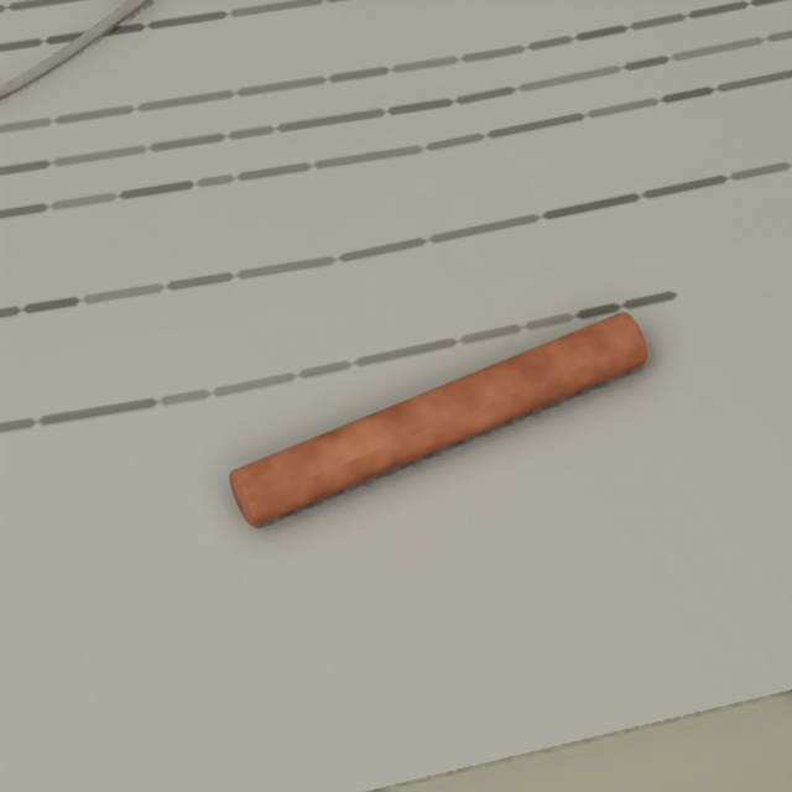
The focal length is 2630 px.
Question: From the image, estimate how long the orange stick really is.
Answer: about 0.086 meters

Question: How wide does the orange stick measure?
Answer: about 0.011 meters

Question: Report the depth value at the orange stick.
Answer: about 0.497 meters

